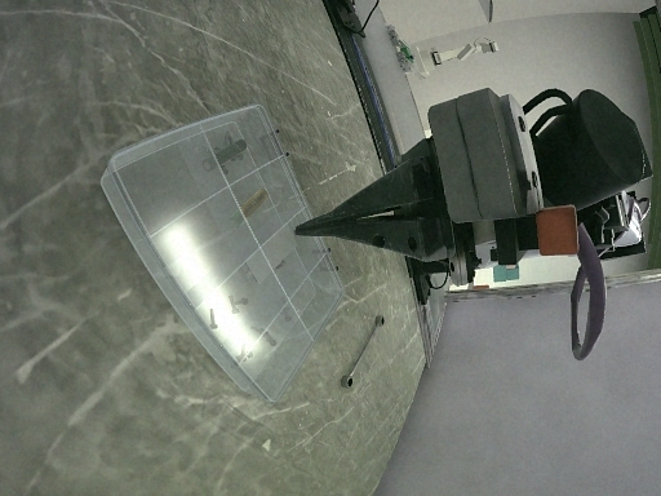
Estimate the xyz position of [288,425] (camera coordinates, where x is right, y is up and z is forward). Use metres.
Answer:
(-0.041, -0.173, 0.240)

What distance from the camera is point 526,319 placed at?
0.670 m

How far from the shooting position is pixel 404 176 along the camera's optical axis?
13.4 centimetres

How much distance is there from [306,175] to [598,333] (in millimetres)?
292

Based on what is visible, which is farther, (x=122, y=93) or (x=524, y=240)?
(x=122, y=93)

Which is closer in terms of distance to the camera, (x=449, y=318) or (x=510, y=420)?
(x=510, y=420)

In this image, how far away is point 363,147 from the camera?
446 millimetres

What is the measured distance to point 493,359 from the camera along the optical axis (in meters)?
0.602

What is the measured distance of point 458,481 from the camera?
0.361m

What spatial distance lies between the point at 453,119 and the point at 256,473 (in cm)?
29.0

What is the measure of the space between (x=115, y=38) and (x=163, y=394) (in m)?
0.253

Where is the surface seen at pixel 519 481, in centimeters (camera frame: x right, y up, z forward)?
(33.2, -40.9, 30.2)

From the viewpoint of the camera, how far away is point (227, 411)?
188 millimetres

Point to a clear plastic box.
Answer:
(216, 194)

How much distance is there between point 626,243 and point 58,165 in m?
0.580

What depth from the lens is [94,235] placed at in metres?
0.126

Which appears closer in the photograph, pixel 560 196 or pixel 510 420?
pixel 560 196

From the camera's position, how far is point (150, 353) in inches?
5.80
